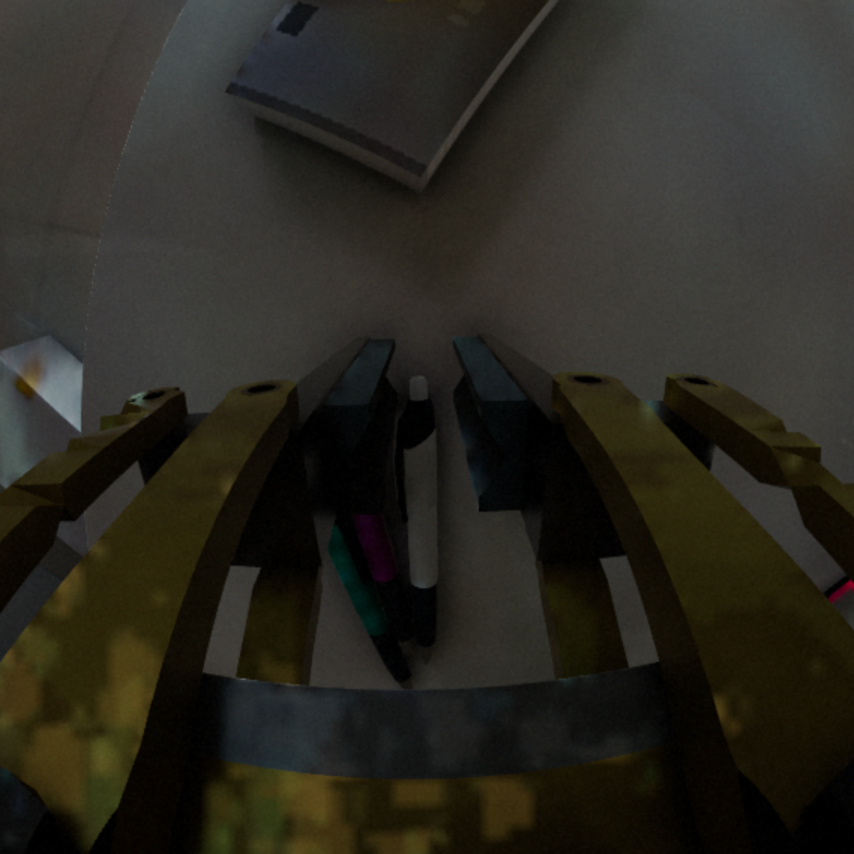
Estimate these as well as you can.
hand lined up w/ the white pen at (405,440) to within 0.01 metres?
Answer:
No.
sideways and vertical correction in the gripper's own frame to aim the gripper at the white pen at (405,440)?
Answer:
0.006 metres to the left; 0.025 metres down.
